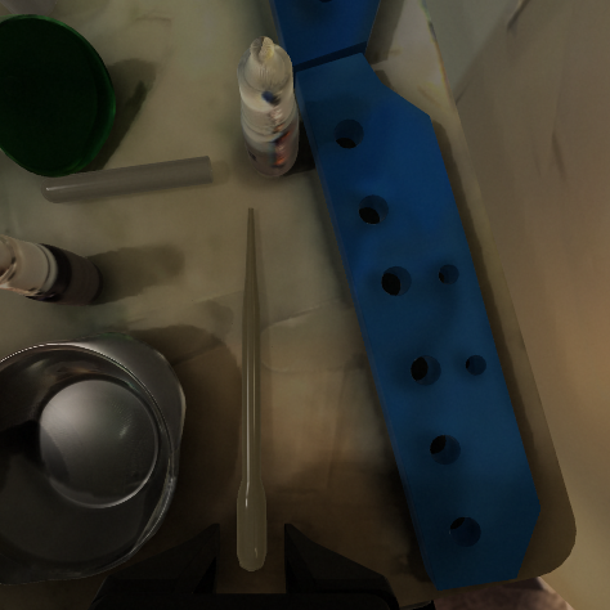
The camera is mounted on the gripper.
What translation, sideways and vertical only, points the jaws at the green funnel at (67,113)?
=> Left 8.3 centimetres / up 18.3 centimetres.
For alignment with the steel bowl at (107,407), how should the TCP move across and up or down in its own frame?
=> Left 6.6 centimetres / up 5.2 centimetres.
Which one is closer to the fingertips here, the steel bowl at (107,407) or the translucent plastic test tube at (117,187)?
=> The steel bowl.
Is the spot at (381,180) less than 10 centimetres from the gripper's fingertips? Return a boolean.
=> False
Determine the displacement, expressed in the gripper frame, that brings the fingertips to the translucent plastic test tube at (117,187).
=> Left 5.8 centimetres / up 14.9 centimetres / forward 2.0 centimetres.
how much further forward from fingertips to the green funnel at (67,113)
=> 3.1 centimetres.
